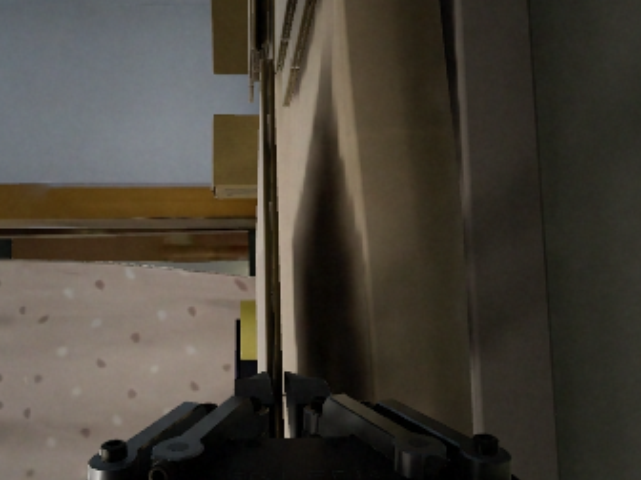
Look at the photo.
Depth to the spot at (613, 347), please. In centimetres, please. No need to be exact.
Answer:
The depth is 26 cm.
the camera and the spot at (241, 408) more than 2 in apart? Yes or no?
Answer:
Yes
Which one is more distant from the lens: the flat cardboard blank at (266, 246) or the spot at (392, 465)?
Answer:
The flat cardboard blank at (266, 246) is the farther one.
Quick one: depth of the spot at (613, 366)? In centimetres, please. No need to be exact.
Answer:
I'd say 26 cm.
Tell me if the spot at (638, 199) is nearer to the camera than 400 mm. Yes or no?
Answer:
Yes
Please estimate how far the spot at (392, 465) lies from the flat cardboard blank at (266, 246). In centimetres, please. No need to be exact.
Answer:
Roughly 13 cm in a straight line.
